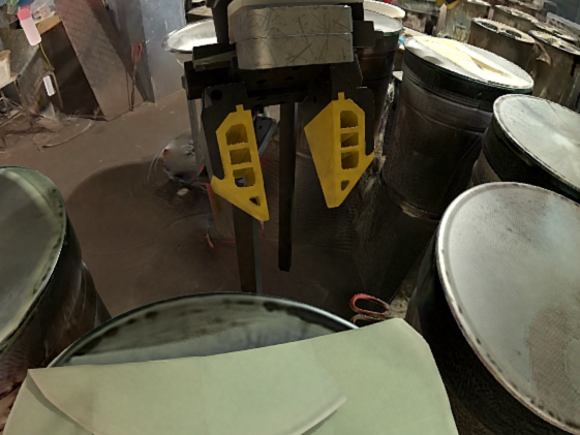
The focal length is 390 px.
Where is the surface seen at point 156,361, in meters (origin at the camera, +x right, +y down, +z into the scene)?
(-0.107, 0.115, 0.286)

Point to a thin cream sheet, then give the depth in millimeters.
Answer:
(455, 52), 962 millimeters

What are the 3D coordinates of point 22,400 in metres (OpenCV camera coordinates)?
(-0.225, 0.150, 0.246)

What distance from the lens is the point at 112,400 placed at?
0.843 feet

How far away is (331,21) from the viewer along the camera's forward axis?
13.4cm

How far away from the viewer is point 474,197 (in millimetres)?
474

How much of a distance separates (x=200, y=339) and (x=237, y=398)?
65 millimetres

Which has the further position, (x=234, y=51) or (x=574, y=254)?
(x=574, y=254)

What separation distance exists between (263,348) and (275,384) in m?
0.034

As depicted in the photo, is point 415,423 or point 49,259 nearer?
point 415,423

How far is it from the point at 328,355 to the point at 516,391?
173 millimetres

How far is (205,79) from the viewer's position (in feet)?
0.691

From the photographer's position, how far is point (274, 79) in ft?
0.688

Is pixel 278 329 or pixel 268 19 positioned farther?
pixel 278 329

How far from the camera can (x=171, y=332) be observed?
1.030 feet

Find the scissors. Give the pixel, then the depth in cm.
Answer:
[366,297], 88.4 cm

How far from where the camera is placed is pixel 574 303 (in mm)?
360

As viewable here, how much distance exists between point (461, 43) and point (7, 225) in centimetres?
126.6

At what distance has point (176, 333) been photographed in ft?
1.029
